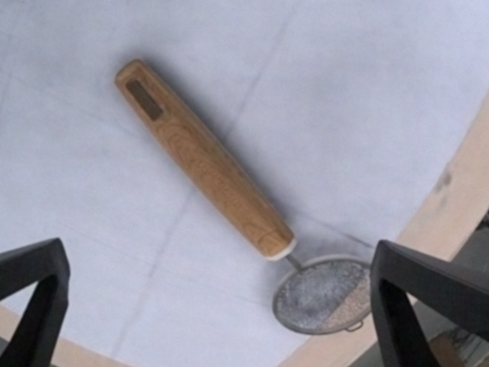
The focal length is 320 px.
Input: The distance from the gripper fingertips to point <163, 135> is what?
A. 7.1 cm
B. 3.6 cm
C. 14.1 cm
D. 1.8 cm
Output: A
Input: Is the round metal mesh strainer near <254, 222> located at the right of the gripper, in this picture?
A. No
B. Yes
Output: B
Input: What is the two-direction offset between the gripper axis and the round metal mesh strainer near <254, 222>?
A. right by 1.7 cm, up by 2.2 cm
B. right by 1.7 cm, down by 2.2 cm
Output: B
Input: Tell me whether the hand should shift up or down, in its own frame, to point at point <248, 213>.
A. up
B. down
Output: B
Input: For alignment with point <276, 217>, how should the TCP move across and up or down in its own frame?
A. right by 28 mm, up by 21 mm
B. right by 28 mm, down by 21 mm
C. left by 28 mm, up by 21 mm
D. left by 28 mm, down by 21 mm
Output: B
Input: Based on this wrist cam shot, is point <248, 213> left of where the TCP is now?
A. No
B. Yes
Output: A
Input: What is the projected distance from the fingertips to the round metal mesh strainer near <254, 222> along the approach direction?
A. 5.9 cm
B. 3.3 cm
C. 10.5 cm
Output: A
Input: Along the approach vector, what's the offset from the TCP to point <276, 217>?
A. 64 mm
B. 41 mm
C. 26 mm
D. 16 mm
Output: A
